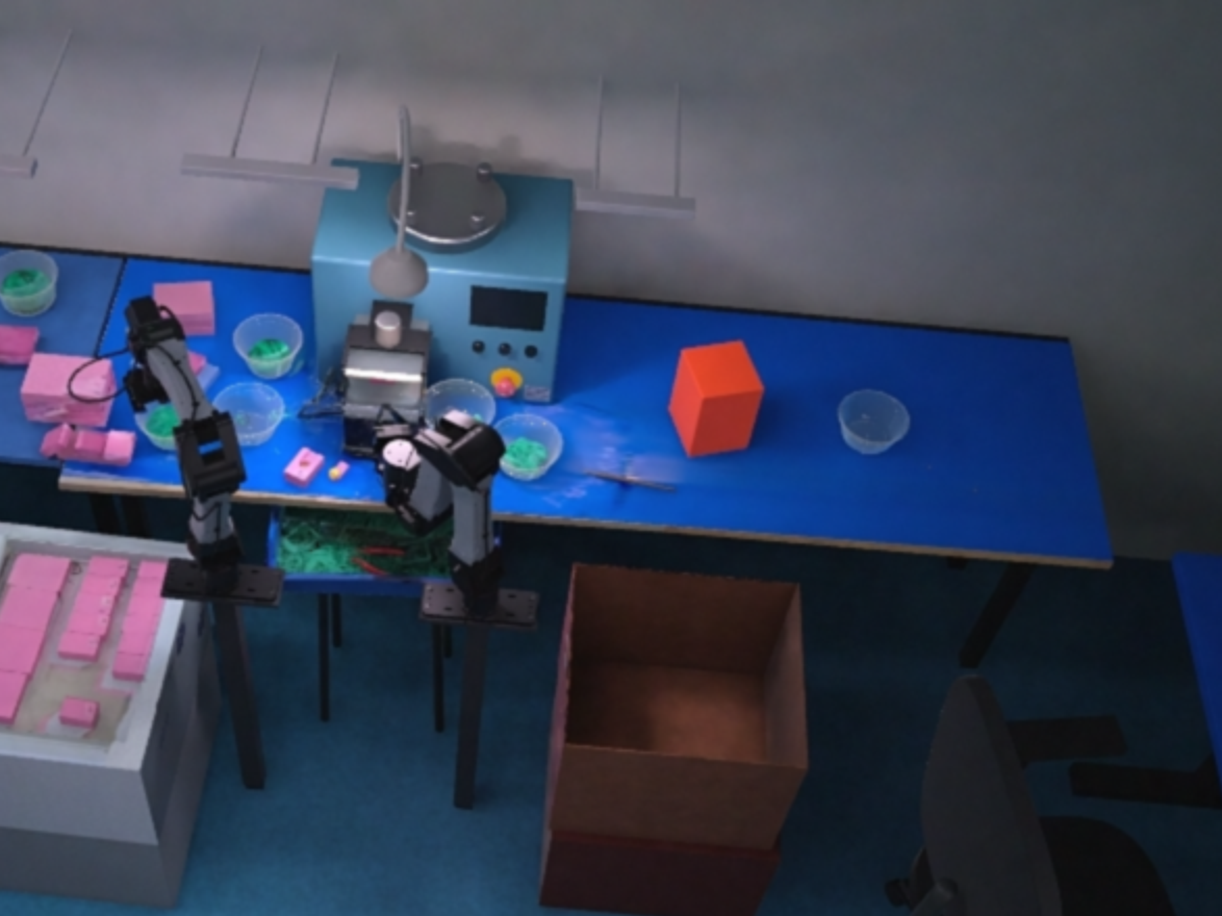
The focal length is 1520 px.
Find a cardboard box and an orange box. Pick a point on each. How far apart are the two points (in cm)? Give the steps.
Cardboard box: pixel (685, 740), depth ≈ 305.5 cm
Orange box: pixel (717, 423), depth ≈ 286.9 cm
Difference across the image ≈ 61.7 cm
Depth difference = 305.5 - 286.9 = 18.6 cm
Straight-line distance = sqrt(difference across the image^2 + depth difference^2) = sqrt(61.7^2 + 18.6^2) = 64.4 cm
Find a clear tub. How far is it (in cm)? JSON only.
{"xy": [548, 440], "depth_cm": 291.3}
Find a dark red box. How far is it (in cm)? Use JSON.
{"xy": [740, 873], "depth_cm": 297.5}
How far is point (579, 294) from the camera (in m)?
3.186
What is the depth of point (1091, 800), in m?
3.385
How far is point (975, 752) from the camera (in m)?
2.260
